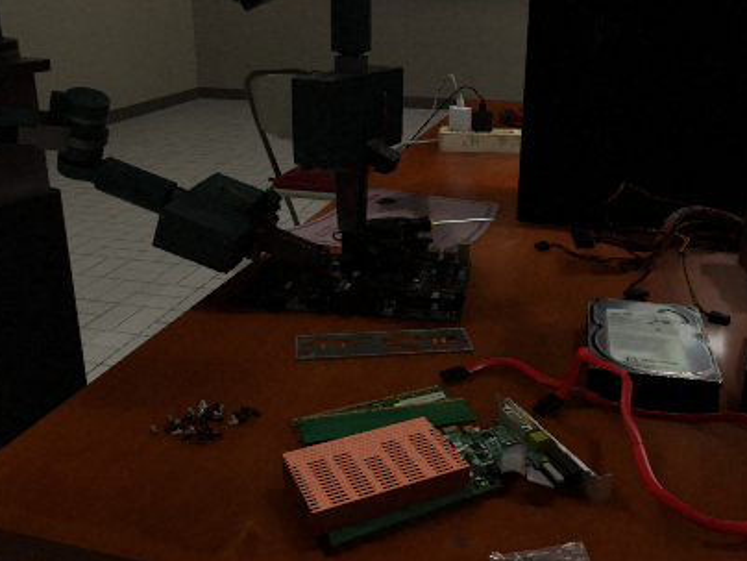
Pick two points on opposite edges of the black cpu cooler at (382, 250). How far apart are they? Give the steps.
Real size ≈ 9.3 cm
Opposite edges: (342, 248), (426, 254)
Size in the image = sqrt((426 - 342)^2 + (254 - 248)^2) = 84 px
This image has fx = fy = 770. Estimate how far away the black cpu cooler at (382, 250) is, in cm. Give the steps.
Distance from the camera = focal length * real size / size in the image = 770 * 9.3 / 84 = 85.3 cm
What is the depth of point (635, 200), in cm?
100.1
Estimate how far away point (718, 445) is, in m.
0.565
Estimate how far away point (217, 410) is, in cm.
60.6
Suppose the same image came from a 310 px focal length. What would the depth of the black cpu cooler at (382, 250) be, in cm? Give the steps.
Distance from the camera = focal length * real size / size in the image = 310 * 9.3 / 84 = 34.3 cm
